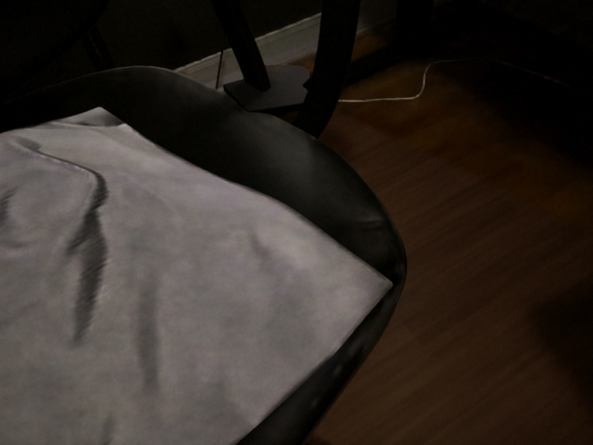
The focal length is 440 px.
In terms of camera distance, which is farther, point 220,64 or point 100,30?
point 220,64

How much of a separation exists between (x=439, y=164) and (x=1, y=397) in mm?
937

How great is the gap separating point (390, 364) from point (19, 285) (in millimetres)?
586

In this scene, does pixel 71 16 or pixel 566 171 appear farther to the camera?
pixel 566 171

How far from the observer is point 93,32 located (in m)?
0.803

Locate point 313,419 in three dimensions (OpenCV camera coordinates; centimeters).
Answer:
(1.2, 14.2, 31.5)

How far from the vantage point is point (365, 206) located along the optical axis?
15.94 inches

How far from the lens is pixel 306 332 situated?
307mm

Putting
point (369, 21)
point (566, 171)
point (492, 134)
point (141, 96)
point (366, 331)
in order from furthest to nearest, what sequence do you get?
point (369, 21) → point (492, 134) → point (566, 171) → point (141, 96) → point (366, 331)

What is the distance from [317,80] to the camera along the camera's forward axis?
463 mm

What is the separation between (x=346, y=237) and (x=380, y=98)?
0.900 meters

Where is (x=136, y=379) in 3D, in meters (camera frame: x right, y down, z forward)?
(-0.104, 0.102, 0.283)

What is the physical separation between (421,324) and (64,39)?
2.233 feet

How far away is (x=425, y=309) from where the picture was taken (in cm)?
79.2

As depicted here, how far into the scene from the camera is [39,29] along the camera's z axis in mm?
466

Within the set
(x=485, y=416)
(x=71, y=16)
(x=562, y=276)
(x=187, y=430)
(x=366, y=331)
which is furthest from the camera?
(x=562, y=276)

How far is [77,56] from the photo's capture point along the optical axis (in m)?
1.013

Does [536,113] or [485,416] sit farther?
[536,113]

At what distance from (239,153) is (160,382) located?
0.246 m

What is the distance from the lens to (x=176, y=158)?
436mm

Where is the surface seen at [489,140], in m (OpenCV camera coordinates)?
(0.465, -0.196, 1.047)

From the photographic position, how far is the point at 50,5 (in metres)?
0.468

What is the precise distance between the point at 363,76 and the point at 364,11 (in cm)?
26.3
